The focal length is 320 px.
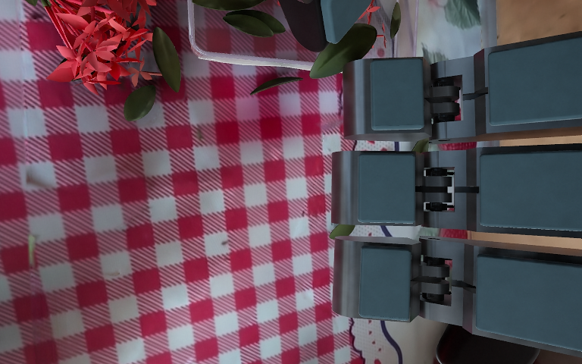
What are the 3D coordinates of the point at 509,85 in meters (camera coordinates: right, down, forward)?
(0.064, -0.028, 0.094)

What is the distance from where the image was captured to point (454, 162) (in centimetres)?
10.8

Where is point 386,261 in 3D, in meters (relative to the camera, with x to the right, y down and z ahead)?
(0.030, 0.025, 0.100)

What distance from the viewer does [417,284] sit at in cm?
10.6

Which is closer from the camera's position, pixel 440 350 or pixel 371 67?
pixel 371 67

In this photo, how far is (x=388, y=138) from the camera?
0.113 meters

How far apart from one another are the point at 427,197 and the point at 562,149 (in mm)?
39

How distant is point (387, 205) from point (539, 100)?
2.02 inches

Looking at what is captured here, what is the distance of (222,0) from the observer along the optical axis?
0.435ft

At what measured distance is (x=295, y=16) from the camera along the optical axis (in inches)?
3.95

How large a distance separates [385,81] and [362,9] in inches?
0.98

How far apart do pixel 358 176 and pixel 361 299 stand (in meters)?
0.038

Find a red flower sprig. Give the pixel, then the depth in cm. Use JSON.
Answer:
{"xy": [83, 21], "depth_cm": 10.6}

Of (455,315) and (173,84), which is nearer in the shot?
(455,315)

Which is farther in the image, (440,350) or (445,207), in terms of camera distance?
(440,350)

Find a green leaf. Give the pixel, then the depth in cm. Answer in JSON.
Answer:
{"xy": [265, 85], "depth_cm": 15.5}

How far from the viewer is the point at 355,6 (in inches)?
3.90

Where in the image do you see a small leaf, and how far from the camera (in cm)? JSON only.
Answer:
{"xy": [136, 108], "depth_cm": 13.4}

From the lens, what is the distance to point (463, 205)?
10.6cm

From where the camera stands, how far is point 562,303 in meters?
0.085
